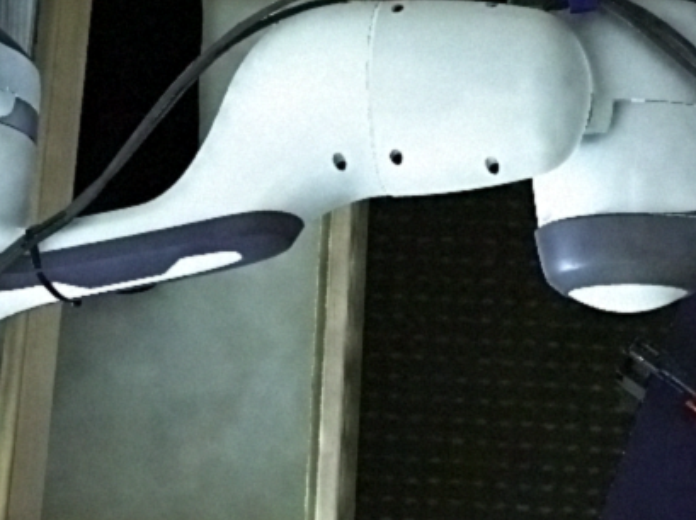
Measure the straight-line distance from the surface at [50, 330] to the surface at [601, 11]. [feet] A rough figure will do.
2

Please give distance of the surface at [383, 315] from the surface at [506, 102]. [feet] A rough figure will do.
5

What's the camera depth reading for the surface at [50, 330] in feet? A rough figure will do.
5

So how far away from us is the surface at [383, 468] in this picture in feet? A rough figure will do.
8

